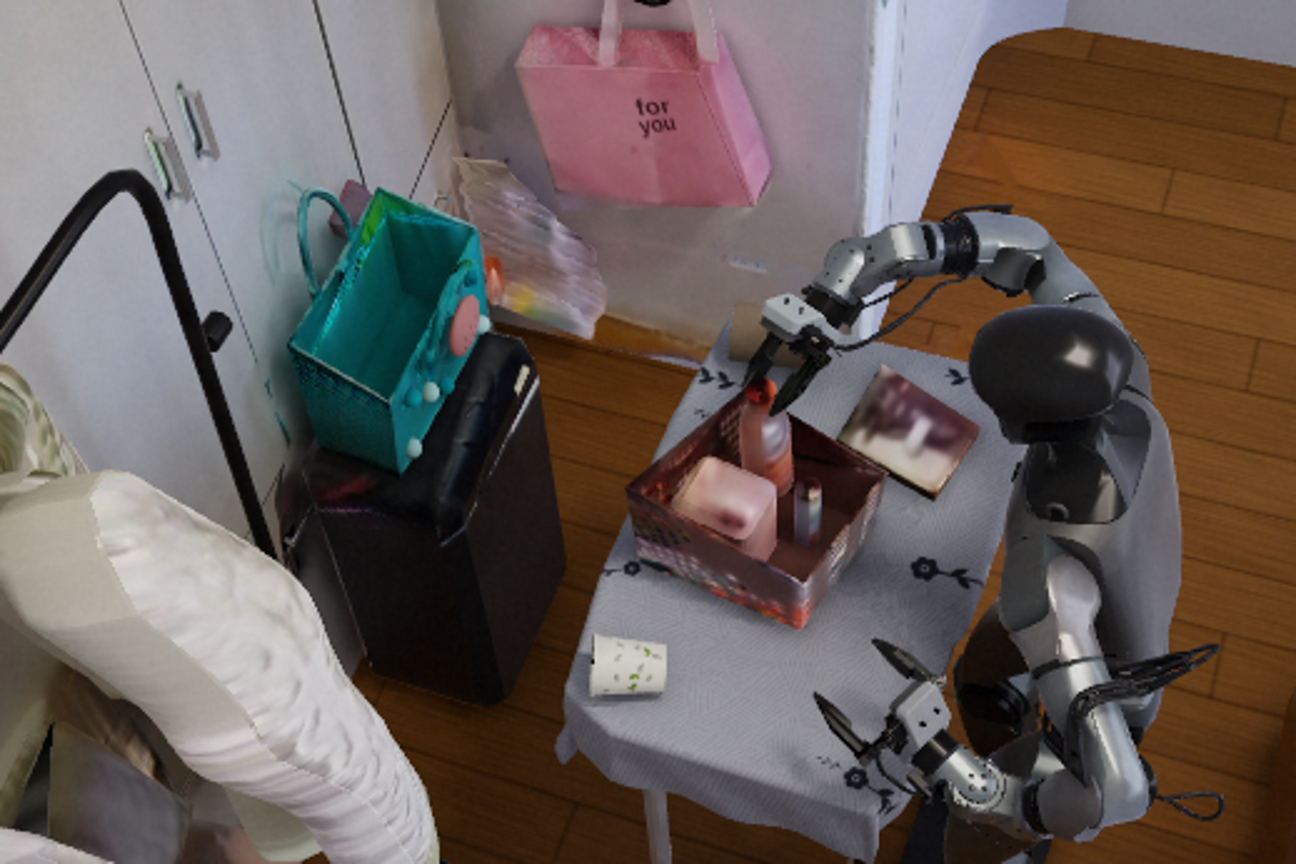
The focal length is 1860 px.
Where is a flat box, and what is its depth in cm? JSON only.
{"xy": [892, 415], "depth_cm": 224.2}
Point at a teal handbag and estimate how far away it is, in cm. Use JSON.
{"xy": [393, 338], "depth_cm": 263.0}
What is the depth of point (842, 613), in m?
2.12
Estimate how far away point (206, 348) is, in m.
1.73
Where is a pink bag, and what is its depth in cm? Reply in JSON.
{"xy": [625, 83], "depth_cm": 265.6}
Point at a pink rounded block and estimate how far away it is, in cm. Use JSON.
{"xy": [730, 515], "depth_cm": 204.7}
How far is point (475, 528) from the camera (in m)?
2.56
